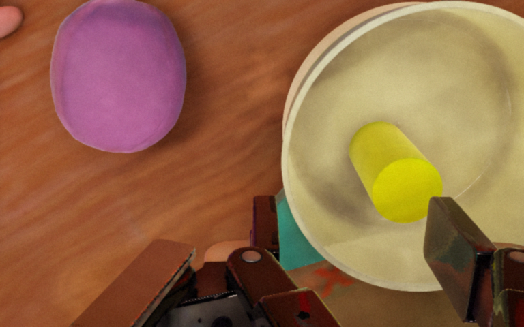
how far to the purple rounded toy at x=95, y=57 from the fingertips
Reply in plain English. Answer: The gap is 0.114 m.
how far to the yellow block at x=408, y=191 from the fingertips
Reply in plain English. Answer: The gap is 0.058 m.
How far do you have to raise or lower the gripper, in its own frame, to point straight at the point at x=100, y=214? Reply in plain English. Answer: Move 0.048 m down.
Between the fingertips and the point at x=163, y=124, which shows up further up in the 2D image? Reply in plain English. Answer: The point at x=163, y=124 is further up in the 2D image.
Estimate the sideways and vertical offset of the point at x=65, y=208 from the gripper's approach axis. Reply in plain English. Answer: Go 0.135 m left and 0.044 m down.
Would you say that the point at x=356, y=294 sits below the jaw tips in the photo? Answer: Yes.
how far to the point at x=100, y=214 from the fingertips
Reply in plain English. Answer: The gap is 0.166 m.
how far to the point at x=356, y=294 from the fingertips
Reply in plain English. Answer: The gap is 0.128 m.
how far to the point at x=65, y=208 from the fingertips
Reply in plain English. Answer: The gap is 0.178 m.
